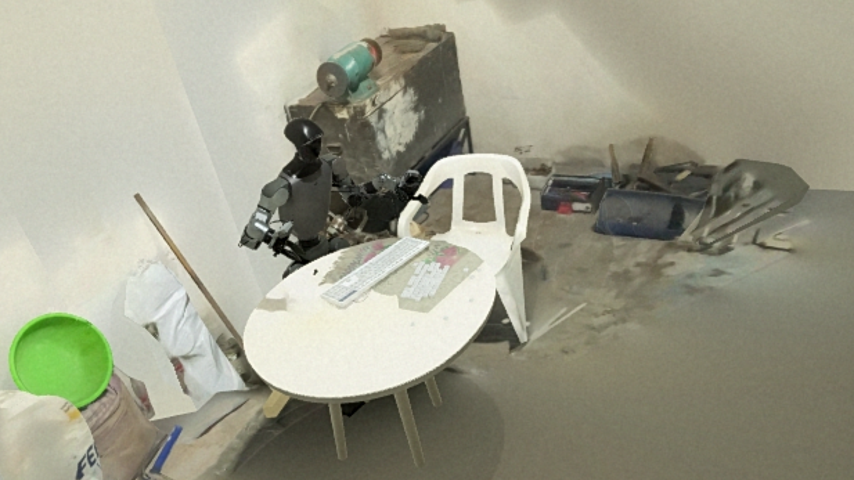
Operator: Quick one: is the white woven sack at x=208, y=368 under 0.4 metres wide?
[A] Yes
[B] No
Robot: [A] Yes
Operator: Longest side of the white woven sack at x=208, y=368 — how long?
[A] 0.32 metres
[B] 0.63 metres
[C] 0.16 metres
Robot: [B] 0.63 metres
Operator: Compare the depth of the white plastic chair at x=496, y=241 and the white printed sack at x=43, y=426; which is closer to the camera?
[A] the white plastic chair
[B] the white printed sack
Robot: [B] the white printed sack
